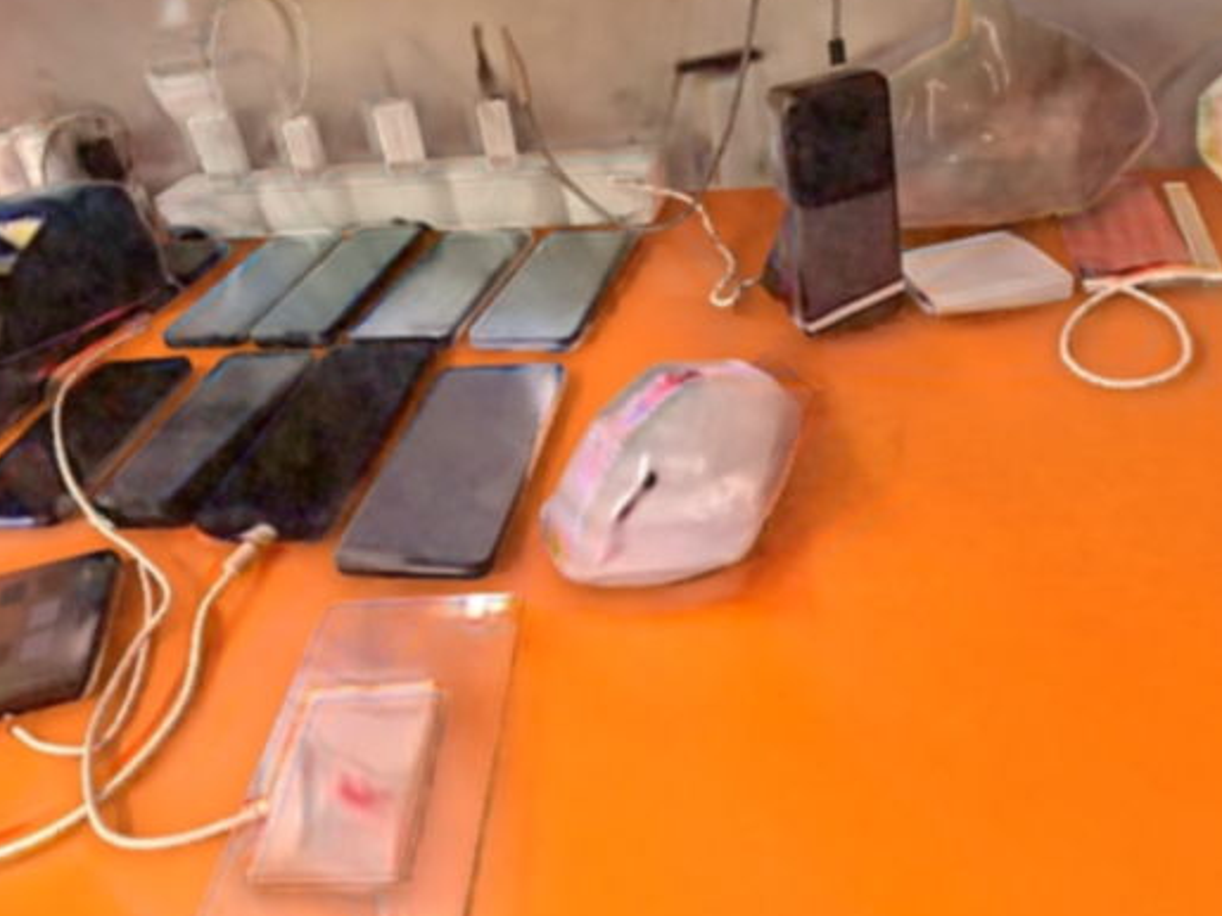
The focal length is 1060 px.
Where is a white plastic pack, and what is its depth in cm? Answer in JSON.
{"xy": [715, 444], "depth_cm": 40.7}
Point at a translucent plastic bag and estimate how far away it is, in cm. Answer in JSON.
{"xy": [962, 145], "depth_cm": 59.0}
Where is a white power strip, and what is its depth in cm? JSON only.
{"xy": [447, 188], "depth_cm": 76.9}
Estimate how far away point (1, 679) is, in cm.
42.7
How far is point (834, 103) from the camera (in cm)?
51.4
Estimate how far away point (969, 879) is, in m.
0.30
